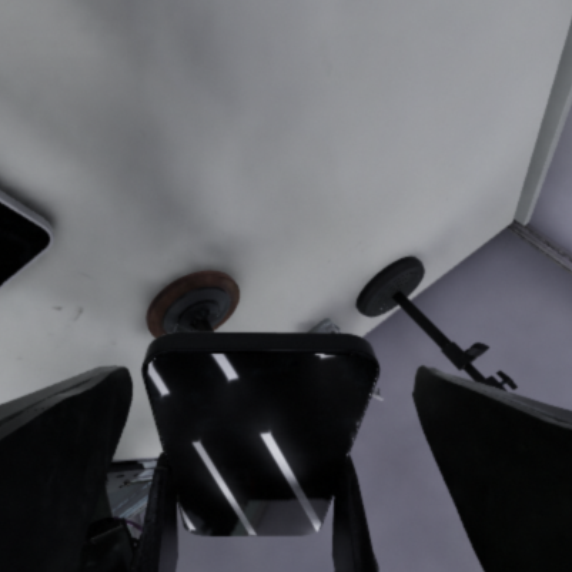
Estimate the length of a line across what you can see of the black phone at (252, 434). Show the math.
Physical size ≈ 7.1 cm
Edges: (158, 434), (356, 434)
Size in pixels = 356 − 158 = 198 px
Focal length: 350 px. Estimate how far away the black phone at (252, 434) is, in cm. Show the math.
Depth = focal length × physical size / size in pixels = 350 × 7.1 / 198 = 12.6 cm
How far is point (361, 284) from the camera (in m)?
0.498
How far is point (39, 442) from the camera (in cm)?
6.7
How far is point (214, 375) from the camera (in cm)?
10.6
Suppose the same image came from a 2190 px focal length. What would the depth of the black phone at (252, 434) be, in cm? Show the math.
Depth = focal length × physical size / size in pixels = 2190 × 7.1 / 198 = 78.5 cm
